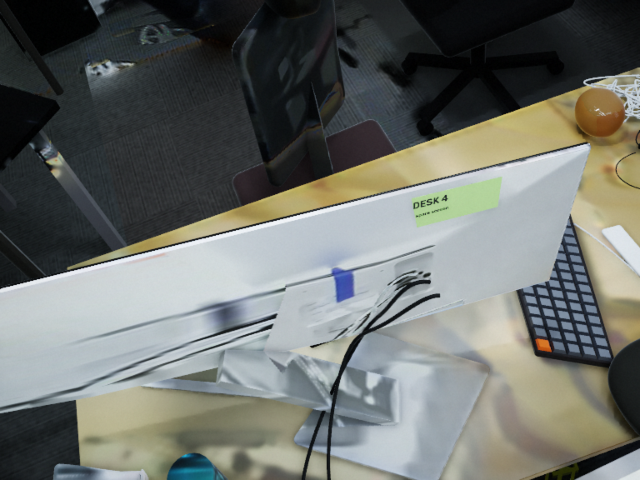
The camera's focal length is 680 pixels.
The span of the orange brown ball from edge to edge is 0.10 m.
Along the camera's viewing axis, the chair seen at column 457, row 33 is 2.19 m out.
Of the monitor and the orange brown ball, the more remote from the camera is the orange brown ball.
